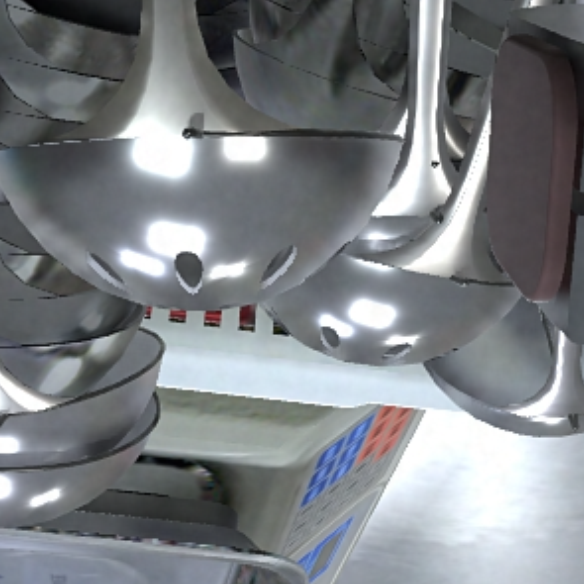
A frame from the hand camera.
Compare the depth of the spot at pixel (264, 493) and the spot at pixel (549, 418); which is closer to the camera? Use a full sentence. In this photo, of the spot at pixel (264, 493) and the spot at pixel (549, 418), the one closer to the camera is the spot at pixel (549, 418).
Tell me the distance between the spot at pixel (347, 359) and the silver slotted ladle at pixel (155, 198). Use a full sentence. Measured in 3D, the distance from the spot at pixel (347, 359) to the silver slotted ladle at pixel (155, 198) is 8.9 centimetres.
What is the distance between the spot at pixel (264, 493) and the spot at pixel (549, 418), measured point to point? Use a full sentence. The segment joining the spot at pixel (264, 493) and the spot at pixel (549, 418) has a length of 18.7 centimetres.
Between the spot at pixel (349, 454) and the silver slotted ladle at pixel (155, 198), which is further from where the shot was taken? Use a full sentence. Measured from the camera, the farther of the silver slotted ladle at pixel (155, 198) and the spot at pixel (349, 454) is the spot at pixel (349, 454).
Compute the depth of the spot at pixel (347, 359) in camera coordinates. Use a full sentence. Measured from the camera, the spot at pixel (347, 359) is 22.4 centimetres away.
which is deeper the spot at pixel (173, 466) or the spot at pixel (131, 367)
Use a full sentence. Looking at the spot at pixel (173, 466) and the spot at pixel (131, 367), the one further back is the spot at pixel (173, 466).
Say the depth of the spot at pixel (32, 428). Use a full sentence. The distance from the camera to the spot at pixel (32, 428) is 20.6 centimetres.
